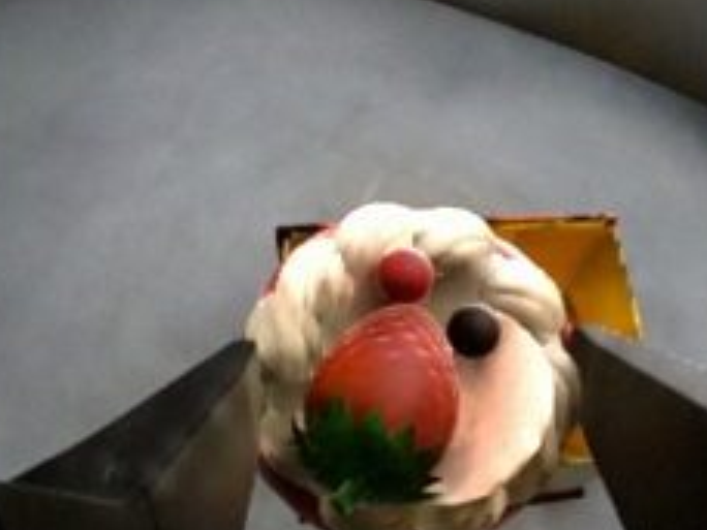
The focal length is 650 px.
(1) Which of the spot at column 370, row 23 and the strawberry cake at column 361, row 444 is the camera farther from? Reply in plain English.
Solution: The more distant is the spot at column 370, row 23.
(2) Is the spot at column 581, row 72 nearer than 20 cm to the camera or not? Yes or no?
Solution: no
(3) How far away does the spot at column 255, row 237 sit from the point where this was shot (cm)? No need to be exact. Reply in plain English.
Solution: Around 36 cm.
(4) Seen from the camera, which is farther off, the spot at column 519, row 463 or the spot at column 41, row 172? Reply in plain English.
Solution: That would be the spot at column 41, row 172.
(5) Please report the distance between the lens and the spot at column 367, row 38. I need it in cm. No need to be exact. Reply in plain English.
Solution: About 43 cm.
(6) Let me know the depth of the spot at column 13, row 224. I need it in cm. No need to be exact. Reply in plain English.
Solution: About 36 cm from the camera.
